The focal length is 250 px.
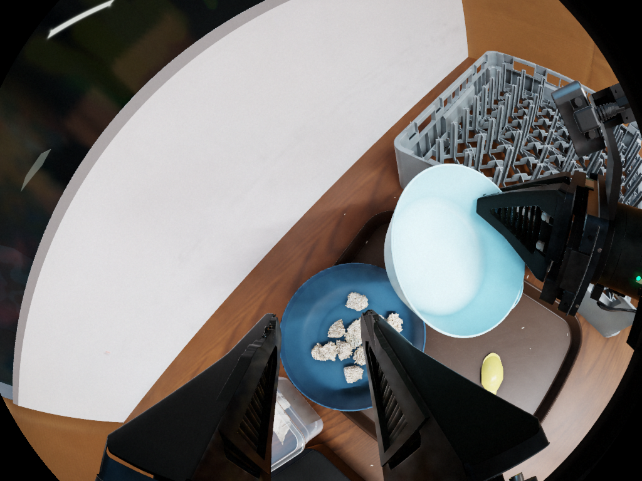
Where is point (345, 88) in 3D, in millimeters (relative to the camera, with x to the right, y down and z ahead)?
(44, -269, 375)

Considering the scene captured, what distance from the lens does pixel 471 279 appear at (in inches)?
7.16

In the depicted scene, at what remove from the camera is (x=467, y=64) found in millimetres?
535

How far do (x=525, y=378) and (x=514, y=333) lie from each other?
6.9 centimetres

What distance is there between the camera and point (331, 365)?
0.33 metres

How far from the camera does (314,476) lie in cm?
24.9

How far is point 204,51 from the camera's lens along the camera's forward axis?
0.685 ft

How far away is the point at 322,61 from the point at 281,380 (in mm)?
494

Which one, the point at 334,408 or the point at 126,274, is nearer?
the point at 334,408

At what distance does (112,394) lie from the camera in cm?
35.6

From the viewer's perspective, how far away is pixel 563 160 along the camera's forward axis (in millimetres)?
297

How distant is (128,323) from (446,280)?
1.595 ft

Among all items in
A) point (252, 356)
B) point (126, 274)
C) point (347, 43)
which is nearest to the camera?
point (252, 356)

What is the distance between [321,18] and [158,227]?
39.7cm

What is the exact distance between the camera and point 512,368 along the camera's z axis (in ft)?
0.75

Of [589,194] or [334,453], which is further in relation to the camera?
[334,453]

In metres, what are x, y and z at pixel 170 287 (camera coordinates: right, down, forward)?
(-0.259, 0.080, 0.361)
